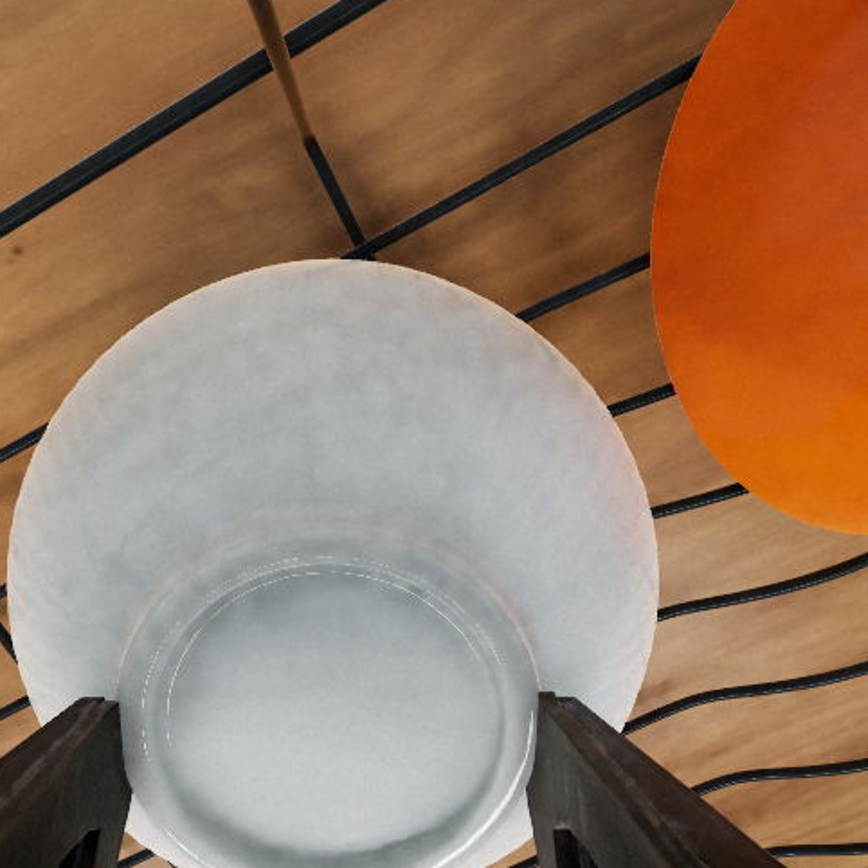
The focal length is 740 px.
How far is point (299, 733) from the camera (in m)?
0.094
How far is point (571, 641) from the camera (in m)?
0.097
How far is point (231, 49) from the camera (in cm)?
16.2
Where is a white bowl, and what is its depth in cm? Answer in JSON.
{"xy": [217, 499], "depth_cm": 9.0}
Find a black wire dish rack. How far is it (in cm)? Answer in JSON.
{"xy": [22, 211], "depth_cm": 11.4}
